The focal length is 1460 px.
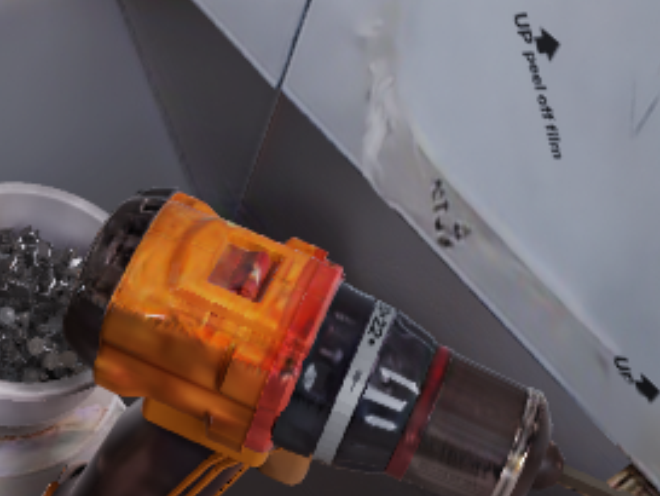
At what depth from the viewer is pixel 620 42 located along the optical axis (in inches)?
24.25

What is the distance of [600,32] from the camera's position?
0.62 m

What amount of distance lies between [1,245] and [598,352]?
0.29m

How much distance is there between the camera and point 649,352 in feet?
2.22

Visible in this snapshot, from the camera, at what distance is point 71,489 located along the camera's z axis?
0.58m

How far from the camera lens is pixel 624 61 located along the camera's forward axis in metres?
0.62

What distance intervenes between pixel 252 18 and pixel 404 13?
122mm

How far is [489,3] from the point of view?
663 millimetres

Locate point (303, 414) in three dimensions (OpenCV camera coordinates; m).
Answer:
(-0.008, 0.051, 0.448)

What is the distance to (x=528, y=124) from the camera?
676 mm

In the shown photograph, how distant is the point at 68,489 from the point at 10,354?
0.08m

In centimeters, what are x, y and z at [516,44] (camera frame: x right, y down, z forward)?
(8.5, -9.3, 66.1)

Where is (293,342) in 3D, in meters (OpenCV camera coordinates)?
(-0.011, 0.028, 0.442)

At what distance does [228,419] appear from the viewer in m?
0.46

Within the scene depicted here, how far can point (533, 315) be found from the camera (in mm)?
727
